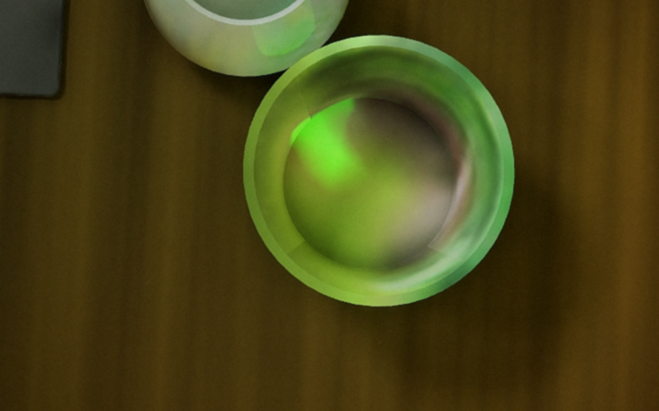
Operator: What distance separates the green cup @ 404,213 from the spot at pixel 271,138? Use centimeters.
Robot: Approx. 5.3 cm
Operator: What distance separates the spot at pixel 122,389 from the spot at pixel 133,219? Use centimeters.
Robot: Approx. 5.1 cm
Operator: What distance separates the spot at pixel 115,311 from the spot at pixel 229,208? Use centimeters.
Robot: Approx. 4.6 cm
